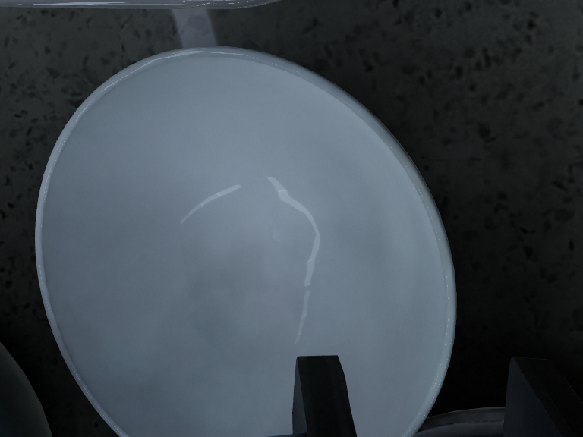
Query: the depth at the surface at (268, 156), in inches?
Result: 11.8
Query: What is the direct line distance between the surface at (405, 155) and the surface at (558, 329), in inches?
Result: 3.7
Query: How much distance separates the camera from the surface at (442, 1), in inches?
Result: 11.1
